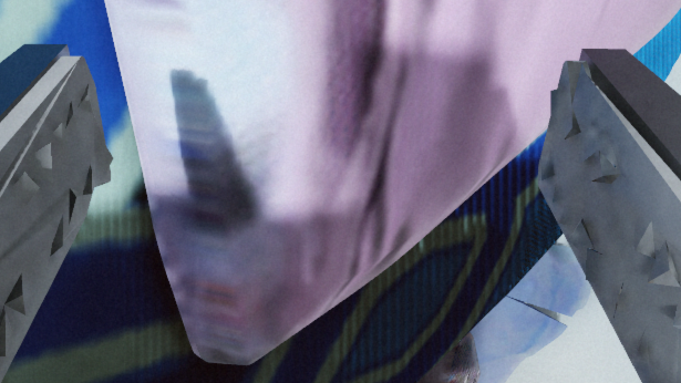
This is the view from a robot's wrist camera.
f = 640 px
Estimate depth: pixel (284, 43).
0.105 meters.
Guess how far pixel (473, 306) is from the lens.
0.270 meters, roughly.
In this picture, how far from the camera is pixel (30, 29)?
Close to 0.107 meters.
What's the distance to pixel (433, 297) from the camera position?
Its depth is about 0.241 meters.
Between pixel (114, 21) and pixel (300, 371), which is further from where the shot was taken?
It would be pixel (300, 371).
